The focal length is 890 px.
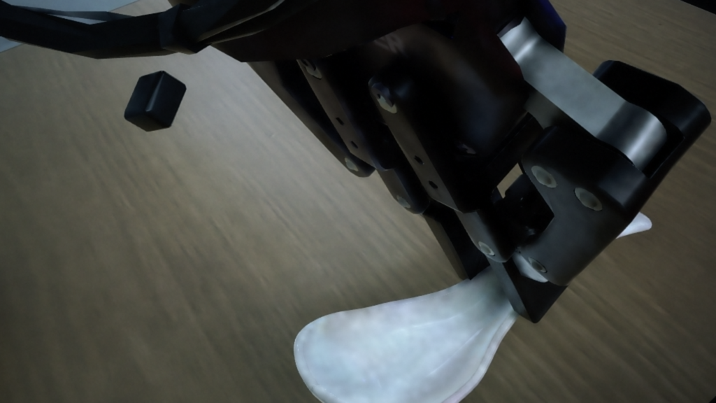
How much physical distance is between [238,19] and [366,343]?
0.15 metres

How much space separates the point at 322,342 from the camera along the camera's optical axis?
0.788 ft

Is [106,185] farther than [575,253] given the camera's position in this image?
Yes

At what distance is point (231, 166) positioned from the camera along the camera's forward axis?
42.1cm

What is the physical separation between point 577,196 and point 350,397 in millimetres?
97

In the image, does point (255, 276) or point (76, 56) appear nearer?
point (255, 276)

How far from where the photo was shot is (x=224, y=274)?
36.0cm

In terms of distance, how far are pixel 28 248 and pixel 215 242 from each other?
0.294 feet

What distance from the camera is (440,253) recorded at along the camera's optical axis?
347 millimetres

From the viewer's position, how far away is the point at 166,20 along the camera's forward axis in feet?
0.41

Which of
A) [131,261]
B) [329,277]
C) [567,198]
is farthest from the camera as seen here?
[131,261]

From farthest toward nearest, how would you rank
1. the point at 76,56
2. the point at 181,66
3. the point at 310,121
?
the point at 76,56 > the point at 181,66 > the point at 310,121

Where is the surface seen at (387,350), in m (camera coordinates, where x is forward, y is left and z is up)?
(0.255, -0.009, -0.043)

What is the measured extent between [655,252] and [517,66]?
191mm

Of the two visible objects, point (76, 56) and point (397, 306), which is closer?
point (397, 306)

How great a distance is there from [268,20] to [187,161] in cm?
32.0

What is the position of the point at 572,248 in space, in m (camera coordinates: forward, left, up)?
(0.183, -0.044, -0.010)

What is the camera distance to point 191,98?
0.48 meters

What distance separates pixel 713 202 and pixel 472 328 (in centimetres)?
13.6

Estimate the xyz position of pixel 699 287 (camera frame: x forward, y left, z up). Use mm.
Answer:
(310, -119, -30)

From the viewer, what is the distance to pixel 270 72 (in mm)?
238

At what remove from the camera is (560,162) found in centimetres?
16.0

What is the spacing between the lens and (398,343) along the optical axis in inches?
10.12
